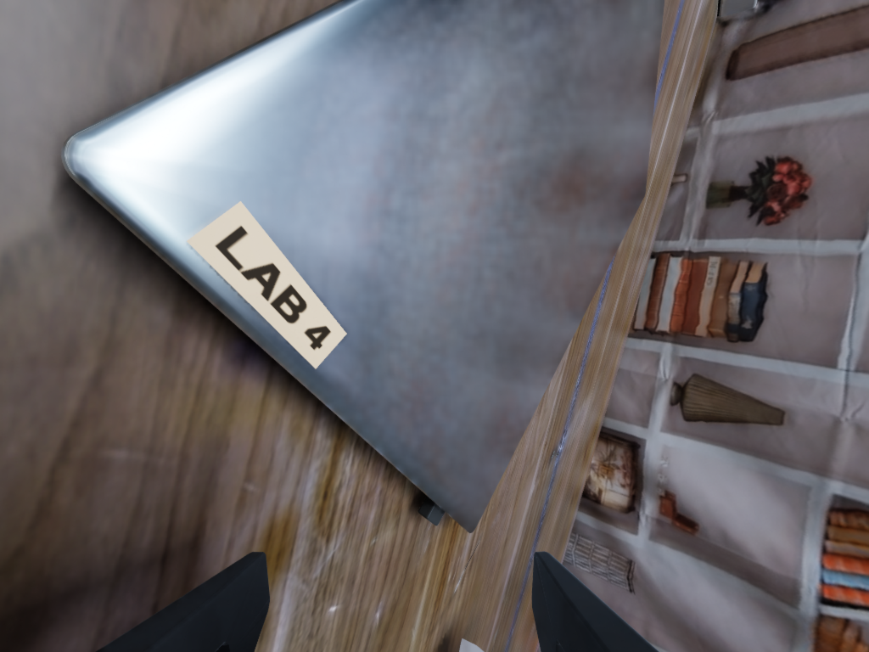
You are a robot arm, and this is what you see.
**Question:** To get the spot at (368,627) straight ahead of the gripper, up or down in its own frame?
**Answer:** In the gripper's own frame, the vertical direction toward the spot at (368,627) is down.

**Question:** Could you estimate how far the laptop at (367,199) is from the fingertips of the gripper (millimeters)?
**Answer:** 90 millimetres from the fingertips.

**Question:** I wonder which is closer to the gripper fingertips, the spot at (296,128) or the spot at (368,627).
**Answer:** The answer is the spot at (296,128).

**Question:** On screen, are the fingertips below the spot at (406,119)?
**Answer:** Yes.

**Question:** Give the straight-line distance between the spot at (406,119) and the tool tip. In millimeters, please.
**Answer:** Around 113 millimetres, I'd say.

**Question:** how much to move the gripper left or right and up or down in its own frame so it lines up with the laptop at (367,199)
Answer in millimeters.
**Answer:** The gripper should go 10 millimetres to the left and 85 millimetres up.

